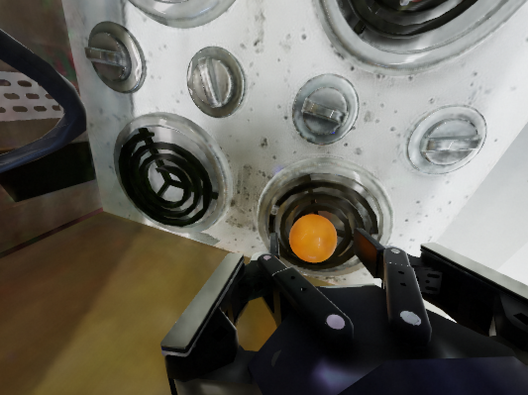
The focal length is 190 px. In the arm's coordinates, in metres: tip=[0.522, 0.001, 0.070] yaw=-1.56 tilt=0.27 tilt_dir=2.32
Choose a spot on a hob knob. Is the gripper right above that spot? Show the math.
Hob knob: at (323, 100)
Spot straight below the gripper: (314, 223)
Offset right in the image ≈ 0.005 m
Offset up in the image ≈ 0.108 m
Image right, in the arm's axes = (cos(yaw), sin(yaw)) = (cos(-1.56), sin(-1.56)) = (0.011, -1.000)
Image up, in the arm's axes = (-sin(yaw), cos(yaw)) = (1.000, 0.011)
Move = offset right · image right + offset up · image up = 0.005 · (0.011, -1.000) + 0.108 · (1.000, 0.011) = (0.108, -0.004) m
Goal = tip + move = (0.522, 0.001) + (0.108, -0.004) = (0.630, -0.003) m
Length of the move = √(0.108² + (-0.004)²) = 0.108 m
Lined up (within 0.02 m)? 0.108 ≥ 0.02, so no
